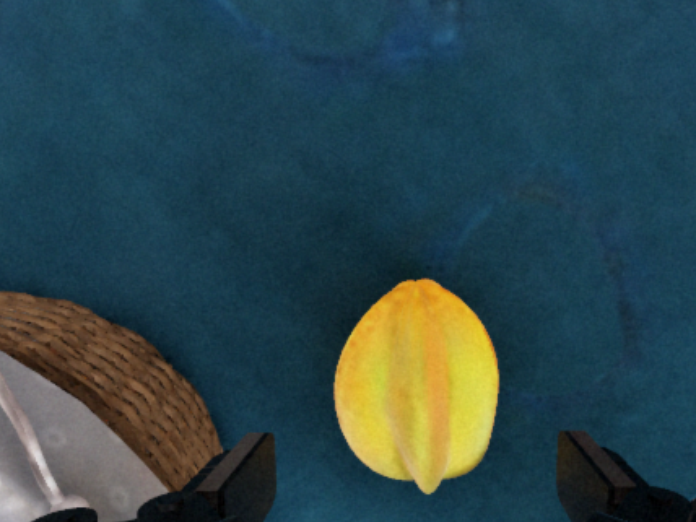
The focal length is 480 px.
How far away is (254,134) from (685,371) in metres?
0.237

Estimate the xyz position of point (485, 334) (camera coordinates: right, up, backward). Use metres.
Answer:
(0.056, -0.030, -0.184)

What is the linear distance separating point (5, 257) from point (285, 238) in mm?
127

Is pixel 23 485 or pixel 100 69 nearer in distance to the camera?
pixel 23 485

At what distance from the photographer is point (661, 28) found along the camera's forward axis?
0.181 m

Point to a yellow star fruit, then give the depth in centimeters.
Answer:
(443,360), 18.0 centimeters

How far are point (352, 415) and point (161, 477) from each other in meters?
0.078

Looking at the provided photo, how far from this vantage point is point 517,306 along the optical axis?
0.219m

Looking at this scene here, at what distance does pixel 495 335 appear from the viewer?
22.4cm

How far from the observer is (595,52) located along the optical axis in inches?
7.35

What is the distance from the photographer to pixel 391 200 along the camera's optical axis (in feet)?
0.703

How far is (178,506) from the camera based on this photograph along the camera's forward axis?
0.098 meters

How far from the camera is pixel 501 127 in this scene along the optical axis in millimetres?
199

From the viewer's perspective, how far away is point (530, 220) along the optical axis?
207mm

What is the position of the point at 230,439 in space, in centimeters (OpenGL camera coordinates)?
(-6.0, -9.7, -26.0)

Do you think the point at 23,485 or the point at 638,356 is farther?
the point at 638,356

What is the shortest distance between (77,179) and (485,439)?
20.8 centimetres
